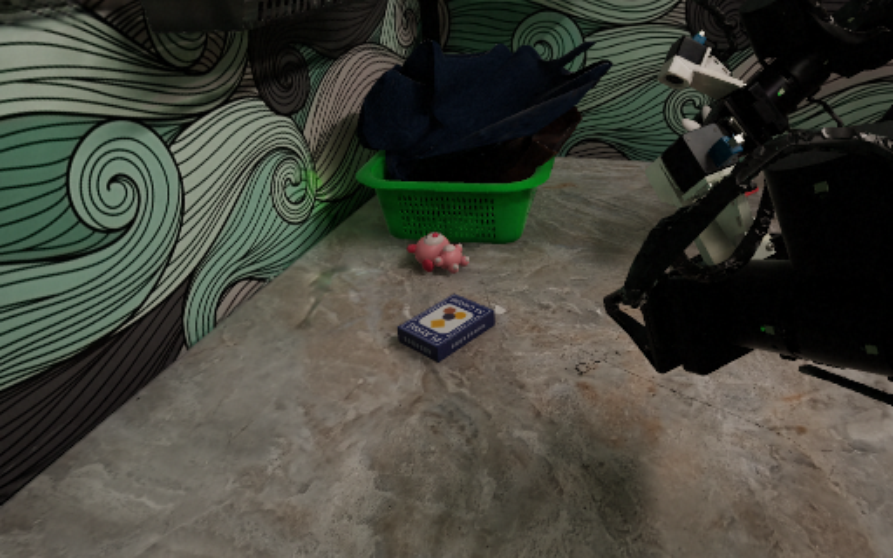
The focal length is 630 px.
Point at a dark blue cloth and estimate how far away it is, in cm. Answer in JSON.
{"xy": [414, 100], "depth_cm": 90.1}
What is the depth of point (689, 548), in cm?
44.0
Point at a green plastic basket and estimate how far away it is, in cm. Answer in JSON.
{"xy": [504, 225], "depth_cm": 85.1}
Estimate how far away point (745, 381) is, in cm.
59.2
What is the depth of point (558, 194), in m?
1.025
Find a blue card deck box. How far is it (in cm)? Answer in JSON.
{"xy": [438, 335], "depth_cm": 65.4}
